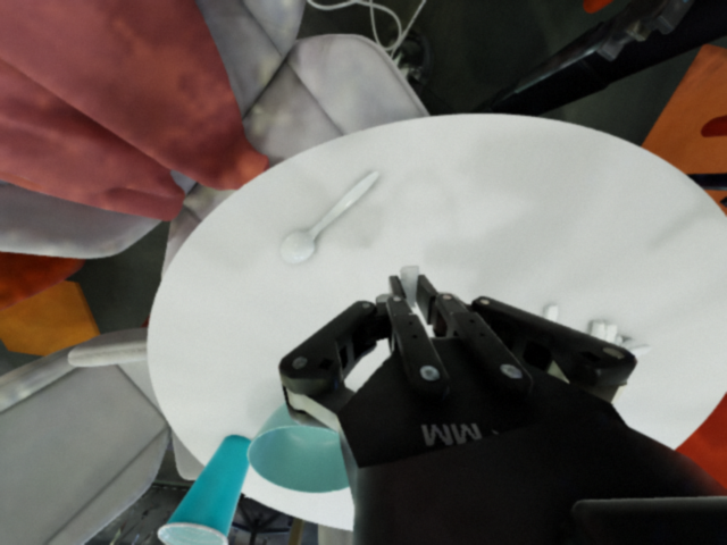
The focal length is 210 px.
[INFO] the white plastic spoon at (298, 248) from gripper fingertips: 125 millimeters
